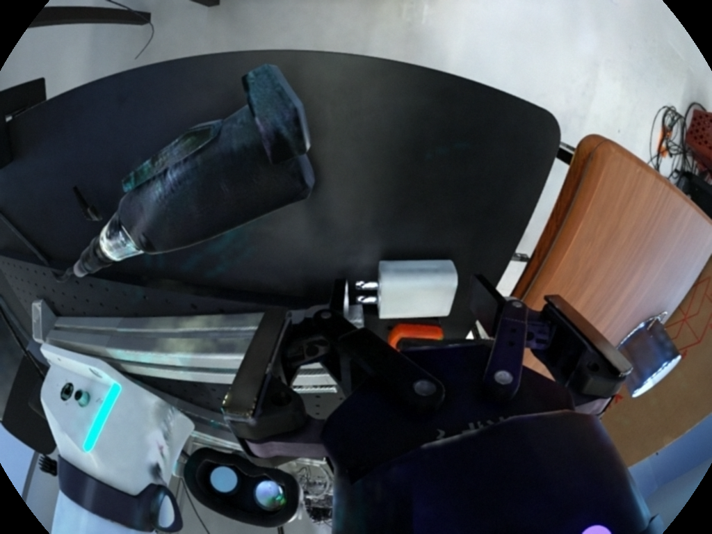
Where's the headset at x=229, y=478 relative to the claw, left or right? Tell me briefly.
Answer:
From what I can see, left.
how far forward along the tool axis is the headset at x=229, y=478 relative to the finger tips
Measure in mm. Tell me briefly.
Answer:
Roughly 14 mm ahead of the tips.
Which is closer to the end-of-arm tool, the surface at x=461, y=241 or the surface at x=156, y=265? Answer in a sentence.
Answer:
The answer is the surface at x=461, y=241.
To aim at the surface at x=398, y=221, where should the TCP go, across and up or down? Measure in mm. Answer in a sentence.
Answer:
Translate 7 mm left and 38 mm up.
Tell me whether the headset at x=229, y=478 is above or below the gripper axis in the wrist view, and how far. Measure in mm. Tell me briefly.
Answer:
362 mm down in the wrist view.
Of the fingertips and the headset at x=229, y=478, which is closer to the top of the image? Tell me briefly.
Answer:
The fingertips are nearer the top of the image than the headset at x=229, y=478.
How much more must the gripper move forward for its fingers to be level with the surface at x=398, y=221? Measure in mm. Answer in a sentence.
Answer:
That'd be 5 mm.
